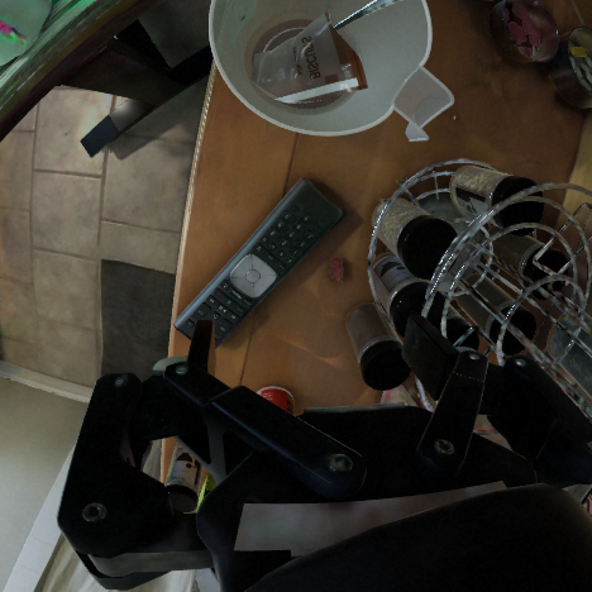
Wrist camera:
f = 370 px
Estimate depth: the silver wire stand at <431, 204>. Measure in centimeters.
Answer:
33.2
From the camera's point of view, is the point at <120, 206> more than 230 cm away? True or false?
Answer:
False.
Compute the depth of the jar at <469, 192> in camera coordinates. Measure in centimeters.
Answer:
27.9
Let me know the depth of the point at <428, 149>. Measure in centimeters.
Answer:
31.6
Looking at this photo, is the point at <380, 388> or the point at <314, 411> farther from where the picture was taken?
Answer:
point at <380, 388>
